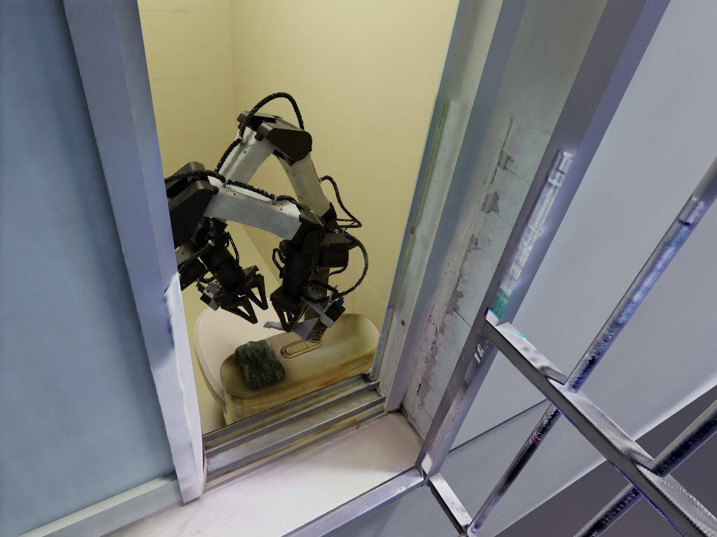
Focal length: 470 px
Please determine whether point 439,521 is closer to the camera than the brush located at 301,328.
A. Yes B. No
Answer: B
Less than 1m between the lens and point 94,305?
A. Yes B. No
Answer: A
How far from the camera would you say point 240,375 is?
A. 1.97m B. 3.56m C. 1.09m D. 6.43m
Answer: C
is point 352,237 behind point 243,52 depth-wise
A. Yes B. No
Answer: B
